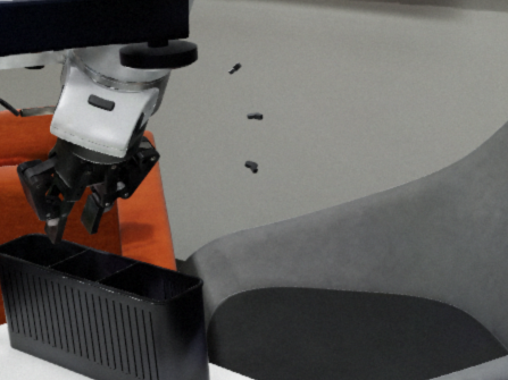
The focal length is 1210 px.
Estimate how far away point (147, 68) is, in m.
0.555
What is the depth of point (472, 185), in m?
2.049
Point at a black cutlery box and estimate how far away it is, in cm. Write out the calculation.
Location: (106, 314)
Opposite edges: (86, 359), (116, 254)
Apparent size = √((116 - 86)² + (359 - 254)²) = 109 px
True size ≈ 10.8 cm
Depth = focal length · true size / apparent size = 1210 · 10.8 / 109 = 119.9 cm
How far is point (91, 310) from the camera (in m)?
1.164
